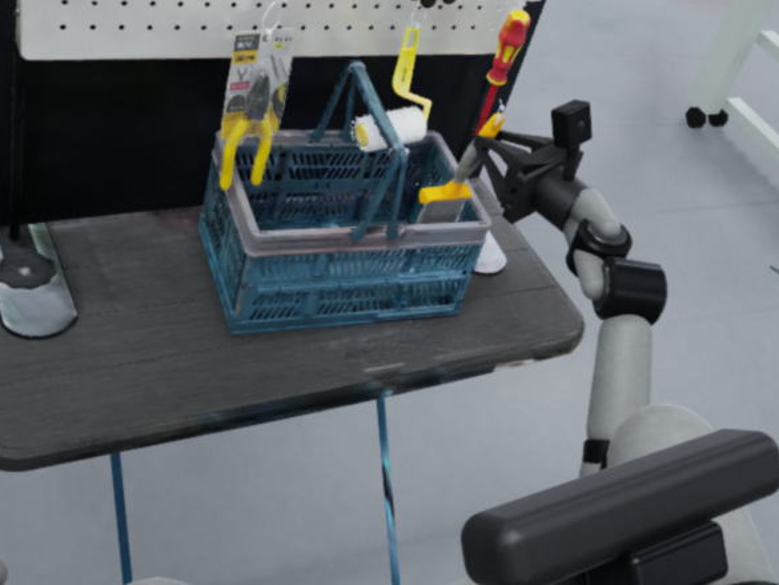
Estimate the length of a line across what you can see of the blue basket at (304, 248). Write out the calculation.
True size ≈ 28.9 cm
Opposite edges: (333, 90), (353, 324)
Size in the image = √((353 − 333)² + (324 − 90)²) = 235 px
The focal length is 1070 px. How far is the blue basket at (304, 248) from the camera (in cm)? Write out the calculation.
Depth = focal length × true size / size in the image = 1070 × 28.9 / 235 = 131.6 cm
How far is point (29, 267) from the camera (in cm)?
121.9
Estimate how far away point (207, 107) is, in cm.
129.1
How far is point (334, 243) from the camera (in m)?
1.210
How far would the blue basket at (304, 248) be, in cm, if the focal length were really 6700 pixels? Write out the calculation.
Depth = focal length × true size / size in the image = 6700 × 28.9 / 235 = 824.0 cm
